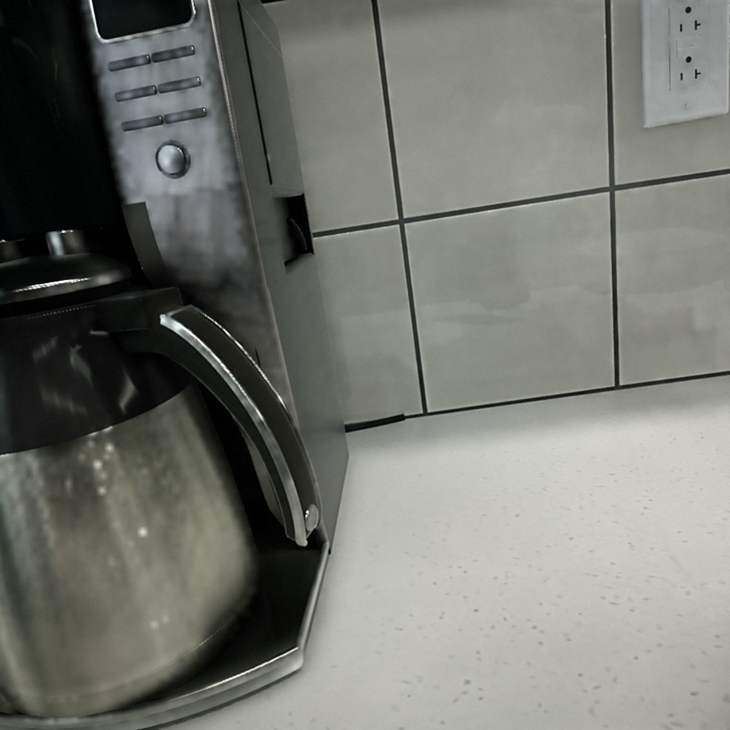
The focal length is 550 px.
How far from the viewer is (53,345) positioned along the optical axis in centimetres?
23.7

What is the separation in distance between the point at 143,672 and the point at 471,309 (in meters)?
0.42

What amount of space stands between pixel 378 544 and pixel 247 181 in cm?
24.7

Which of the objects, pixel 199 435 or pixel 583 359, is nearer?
pixel 199 435

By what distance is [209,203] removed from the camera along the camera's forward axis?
274mm

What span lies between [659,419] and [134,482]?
44.8cm

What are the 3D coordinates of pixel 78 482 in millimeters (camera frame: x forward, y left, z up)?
(238, 123, -50)

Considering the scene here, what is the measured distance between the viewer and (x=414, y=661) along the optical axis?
0.913ft

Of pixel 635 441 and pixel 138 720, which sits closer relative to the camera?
pixel 138 720

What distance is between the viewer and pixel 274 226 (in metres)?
0.32

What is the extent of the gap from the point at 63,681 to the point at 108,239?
0.21 meters

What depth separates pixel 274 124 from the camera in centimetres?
35.3

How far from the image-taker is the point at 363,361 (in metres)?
0.57

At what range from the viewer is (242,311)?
29.1cm

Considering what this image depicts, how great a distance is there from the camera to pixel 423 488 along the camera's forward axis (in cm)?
44.3

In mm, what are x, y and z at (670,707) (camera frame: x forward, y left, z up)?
(235, -130, -145)
